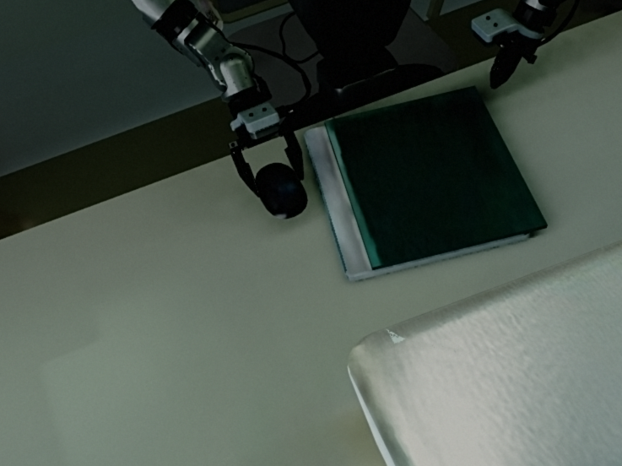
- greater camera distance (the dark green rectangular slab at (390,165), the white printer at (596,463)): The dark green rectangular slab.
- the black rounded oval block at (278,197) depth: 1.41 m.
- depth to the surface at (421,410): 1.00 m.
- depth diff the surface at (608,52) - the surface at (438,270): 0.29 m.
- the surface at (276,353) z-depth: 1.28 m.
